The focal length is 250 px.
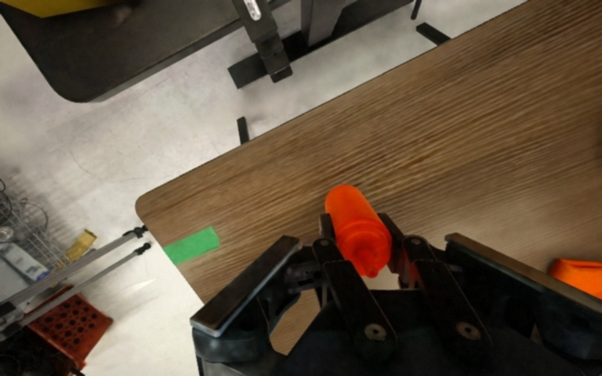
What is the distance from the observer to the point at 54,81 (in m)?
0.187

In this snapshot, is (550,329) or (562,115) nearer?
(550,329)

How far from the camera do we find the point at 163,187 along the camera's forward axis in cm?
24.6

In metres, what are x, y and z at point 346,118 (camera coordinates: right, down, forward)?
(0.041, -0.062, 0.227)

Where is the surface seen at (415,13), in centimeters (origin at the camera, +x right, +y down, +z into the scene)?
(35.1, -53.7, 78.0)

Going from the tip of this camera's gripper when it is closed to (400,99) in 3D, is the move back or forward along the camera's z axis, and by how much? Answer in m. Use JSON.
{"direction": "forward", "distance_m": 0.050}

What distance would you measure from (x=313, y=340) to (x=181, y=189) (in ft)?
0.702

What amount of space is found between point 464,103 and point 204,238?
0.279 metres

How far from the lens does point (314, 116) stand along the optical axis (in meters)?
0.226

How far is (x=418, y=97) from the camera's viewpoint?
221 mm

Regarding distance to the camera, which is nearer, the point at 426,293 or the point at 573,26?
the point at 426,293

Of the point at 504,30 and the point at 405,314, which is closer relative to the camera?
the point at 405,314

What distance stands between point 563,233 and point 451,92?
0.646 ft

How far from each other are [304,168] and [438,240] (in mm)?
161

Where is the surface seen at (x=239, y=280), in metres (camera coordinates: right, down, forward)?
(-0.023, 0.034, 0.094)

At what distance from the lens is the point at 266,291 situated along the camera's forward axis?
9.9 centimetres

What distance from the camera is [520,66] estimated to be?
214mm

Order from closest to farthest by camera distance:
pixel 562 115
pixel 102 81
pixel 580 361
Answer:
pixel 580 361
pixel 102 81
pixel 562 115

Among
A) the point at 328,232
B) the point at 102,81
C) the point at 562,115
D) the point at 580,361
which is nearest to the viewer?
the point at 580,361

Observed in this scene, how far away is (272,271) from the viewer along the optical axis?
10.0 cm

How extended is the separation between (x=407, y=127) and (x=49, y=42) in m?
0.283

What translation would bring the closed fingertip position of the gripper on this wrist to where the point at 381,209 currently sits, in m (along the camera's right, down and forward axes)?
(0.046, -0.004, 0.083)

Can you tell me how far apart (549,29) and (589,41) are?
1.41 inches

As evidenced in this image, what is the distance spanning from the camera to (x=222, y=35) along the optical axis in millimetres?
187

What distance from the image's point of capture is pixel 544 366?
0.066m

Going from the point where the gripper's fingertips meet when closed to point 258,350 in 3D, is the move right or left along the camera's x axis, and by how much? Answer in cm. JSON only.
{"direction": "left", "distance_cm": 4.7}

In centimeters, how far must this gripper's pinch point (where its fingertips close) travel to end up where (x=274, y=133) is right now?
11.2
